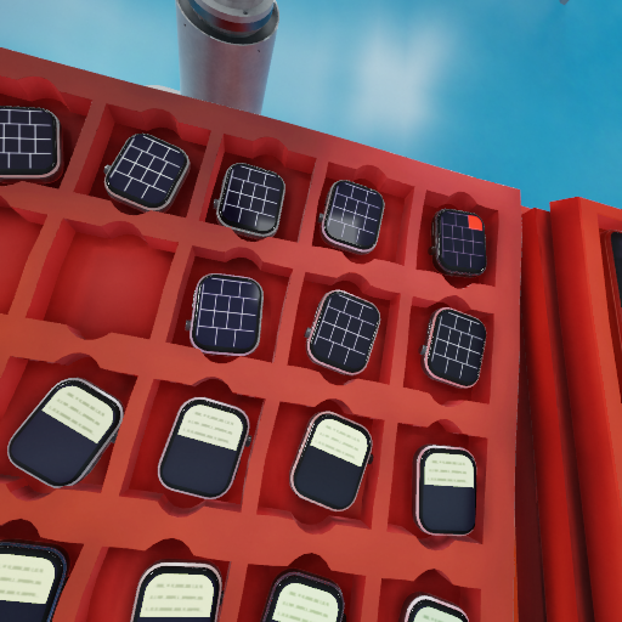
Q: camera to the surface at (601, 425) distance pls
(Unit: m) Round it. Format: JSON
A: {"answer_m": 0.23}
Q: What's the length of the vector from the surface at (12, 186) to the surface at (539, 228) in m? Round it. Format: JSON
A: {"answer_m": 0.36}
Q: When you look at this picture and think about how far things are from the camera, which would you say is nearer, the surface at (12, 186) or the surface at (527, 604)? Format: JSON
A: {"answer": "surface at (12, 186)"}
